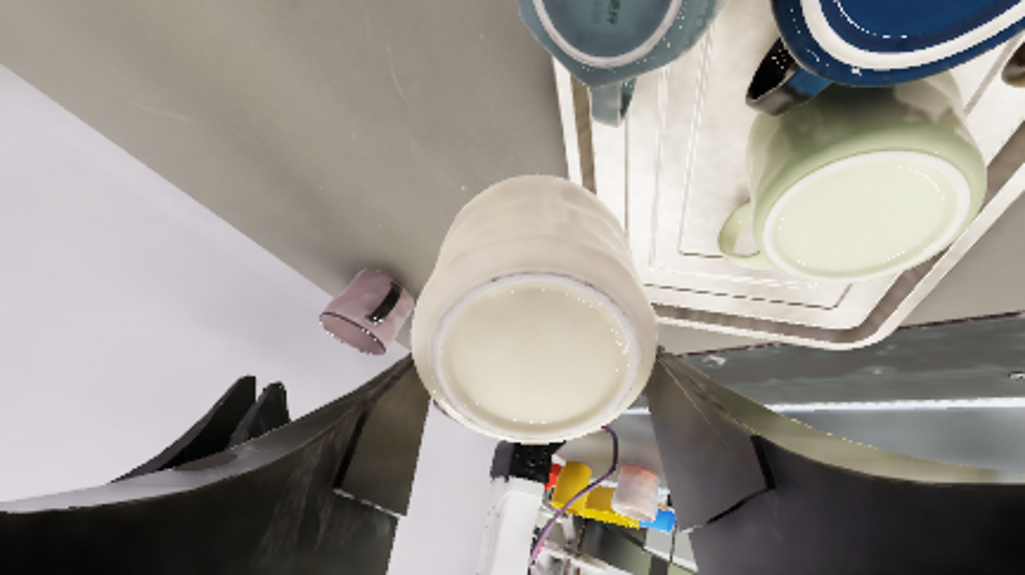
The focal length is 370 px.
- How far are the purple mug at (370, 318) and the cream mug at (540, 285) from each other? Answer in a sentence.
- The estimated distance from the cream mug at (540, 285) to the purple mug at (370, 318) is 0.393 m.
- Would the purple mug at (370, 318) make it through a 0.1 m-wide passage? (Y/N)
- Y
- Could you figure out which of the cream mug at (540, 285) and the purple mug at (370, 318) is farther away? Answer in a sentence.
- Of the cream mug at (540, 285) and the purple mug at (370, 318), the one farther from the camera is the purple mug.
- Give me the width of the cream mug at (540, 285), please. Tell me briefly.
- In reality, the cream mug at (540, 285) is 0.075 m wide.
